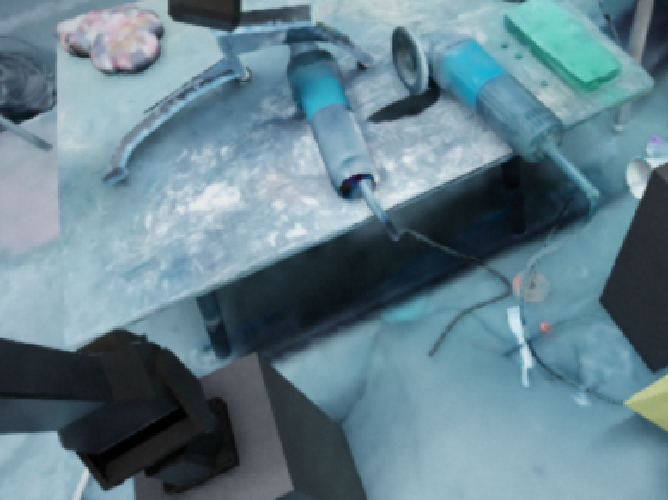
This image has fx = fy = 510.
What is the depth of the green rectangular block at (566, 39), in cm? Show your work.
True size: about 7.5 cm
Edge pixels: (543, 65), (582, 24)
Size in the image = sqrt((582 - 543)^2 + (65 - 24)^2) = 57 px
Distance from the camera = focal length * true size / size in the image = 510 * 7.5 / 57 = 67.1 cm
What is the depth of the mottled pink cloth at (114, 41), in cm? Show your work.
True size: about 16.8 cm
Edge pixels: (66, 52), (164, 31)
Size in the image = sqrt((164 - 66)^2 + (52 - 31)^2) = 100 px
Distance from the camera = focal length * true size / size in the image = 510 * 16.8 / 100 = 85.7 cm
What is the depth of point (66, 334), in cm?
56.9
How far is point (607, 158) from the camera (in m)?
1.033
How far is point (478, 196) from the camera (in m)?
1.039
